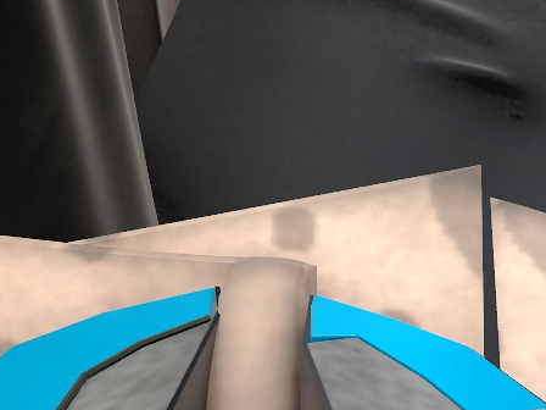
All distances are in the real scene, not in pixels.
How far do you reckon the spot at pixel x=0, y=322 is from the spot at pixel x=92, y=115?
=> 23cm
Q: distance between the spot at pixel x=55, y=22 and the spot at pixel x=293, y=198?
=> 41cm
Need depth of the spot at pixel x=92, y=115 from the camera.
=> 31cm
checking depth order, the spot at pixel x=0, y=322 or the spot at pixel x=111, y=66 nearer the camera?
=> The spot at pixel x=0, y=322
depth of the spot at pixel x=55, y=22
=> 25cm
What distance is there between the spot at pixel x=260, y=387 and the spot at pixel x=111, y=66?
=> 30cm
